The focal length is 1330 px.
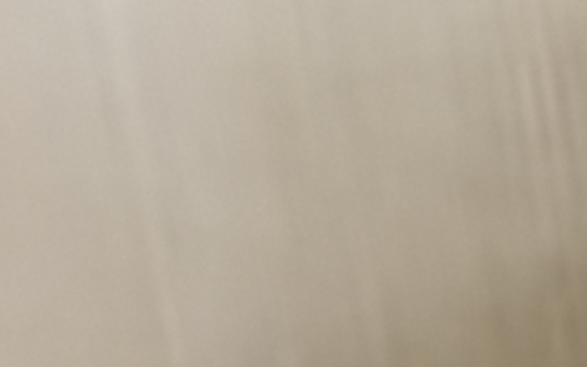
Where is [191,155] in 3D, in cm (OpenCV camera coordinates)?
(-2.1, -0.6, 27.8)

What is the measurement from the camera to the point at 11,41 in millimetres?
277

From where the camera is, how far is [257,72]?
0.907ft

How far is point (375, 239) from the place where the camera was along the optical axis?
0.279 m

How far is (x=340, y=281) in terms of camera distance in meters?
0.280

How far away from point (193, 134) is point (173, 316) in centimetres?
3.9

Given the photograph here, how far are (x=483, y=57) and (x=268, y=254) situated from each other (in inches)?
2.39

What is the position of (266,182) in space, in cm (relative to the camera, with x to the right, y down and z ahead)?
(-0.6, 0.0, 27.8)

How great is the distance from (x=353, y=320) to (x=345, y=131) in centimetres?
4.0

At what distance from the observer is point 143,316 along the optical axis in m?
0.281

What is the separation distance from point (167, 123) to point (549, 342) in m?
0.093

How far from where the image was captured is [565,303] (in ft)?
0.917

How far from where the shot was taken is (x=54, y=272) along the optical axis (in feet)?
0.922

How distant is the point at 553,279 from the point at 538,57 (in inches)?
1.85

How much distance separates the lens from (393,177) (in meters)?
0.278

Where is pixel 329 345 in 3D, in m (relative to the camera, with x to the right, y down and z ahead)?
(0.008, 0.035, 0.281)

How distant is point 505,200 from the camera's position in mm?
278
